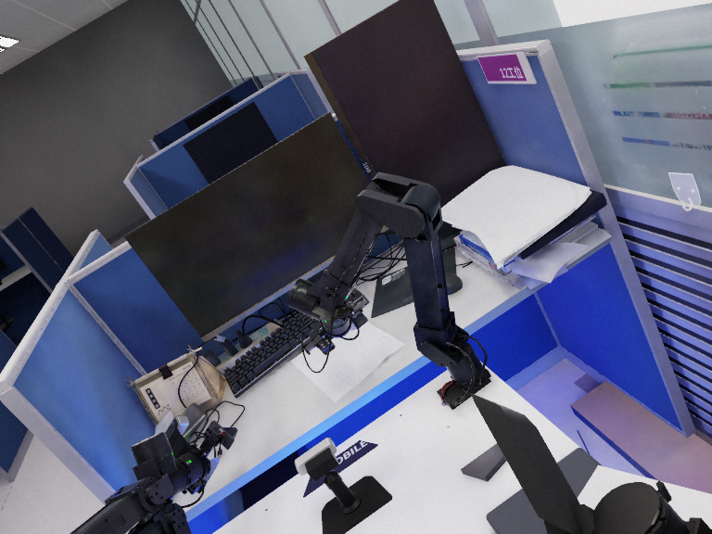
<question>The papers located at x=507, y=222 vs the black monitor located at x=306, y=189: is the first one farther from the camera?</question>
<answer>no</answer>
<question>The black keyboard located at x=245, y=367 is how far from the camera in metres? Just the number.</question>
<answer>1.61</answer>
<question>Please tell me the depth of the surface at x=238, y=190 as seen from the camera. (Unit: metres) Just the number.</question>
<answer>1.54</answer>
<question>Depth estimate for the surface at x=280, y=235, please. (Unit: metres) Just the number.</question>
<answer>1.60</answer>
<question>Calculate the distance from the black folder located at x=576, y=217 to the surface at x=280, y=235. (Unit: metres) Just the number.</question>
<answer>0.75</answer>
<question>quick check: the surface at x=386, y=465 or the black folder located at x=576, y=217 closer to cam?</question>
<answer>surface at x=386, y=465</answer>
